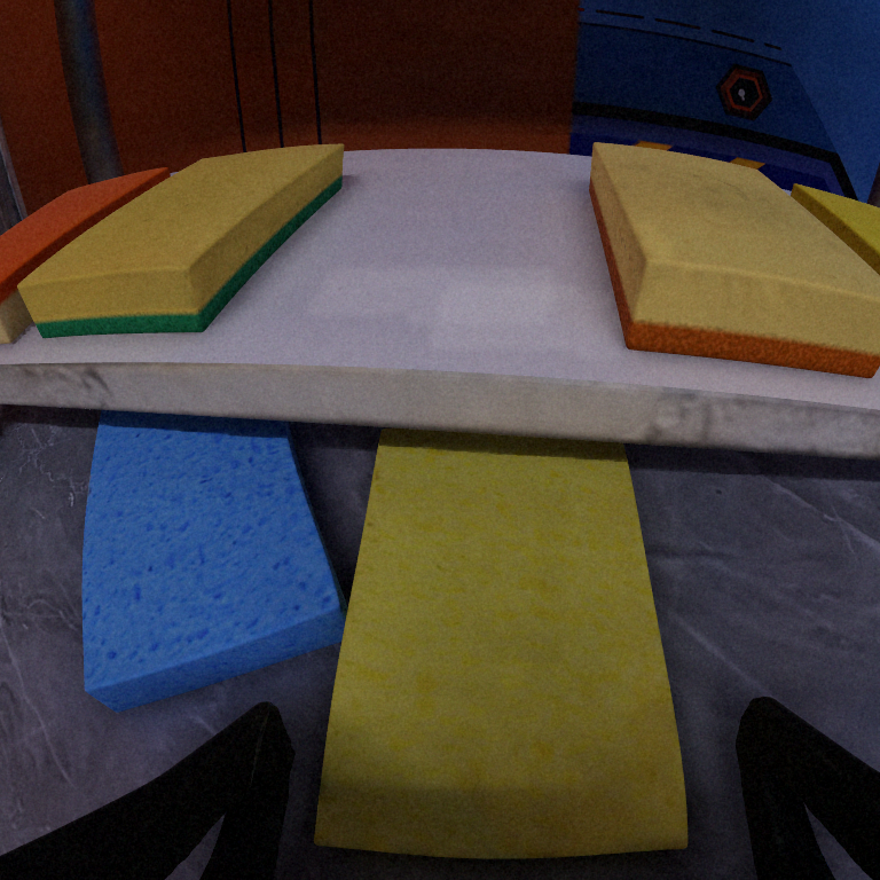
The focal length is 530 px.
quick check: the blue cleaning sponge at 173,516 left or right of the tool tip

With the gripper as reference, the blue cleaning sponge at 173,516 sits to the left.

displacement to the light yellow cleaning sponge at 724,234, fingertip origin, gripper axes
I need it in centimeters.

Your fingertips get to the light yellow cleaning sponge at 724,234 if you move the hand 5.0 cm to the right, 9.2 cm up and 5.7 cm forward.

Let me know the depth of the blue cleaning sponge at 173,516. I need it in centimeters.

As far as I can tell, the blue cleaning sponge at 173,516 is 13.1 cm from the camera.

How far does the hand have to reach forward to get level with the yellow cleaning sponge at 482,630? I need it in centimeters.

Along the tool axis, the yellow cleaning sponge at 482,630 sits beyond the tool tip by 2.8 cm.

